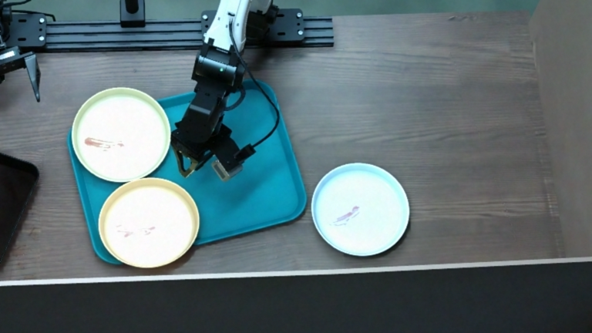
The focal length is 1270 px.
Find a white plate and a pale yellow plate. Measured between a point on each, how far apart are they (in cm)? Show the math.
White plate: pixel (375, 200), depth ≈ 241.3 cm
Pale yellow plate: pixel (119, 135), depth ≈ 241.1 cm
Offset across the image ≈ 50.2 cm
Depth offset = 241.3 − 241.1 = 0.2 cm
Distance = √(offset across the image² + depth offset²) = √(50.2² + 0.2²) = 50.2 cm
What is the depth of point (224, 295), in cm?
143.5
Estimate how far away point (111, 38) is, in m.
2.48
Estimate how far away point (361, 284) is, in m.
1.43
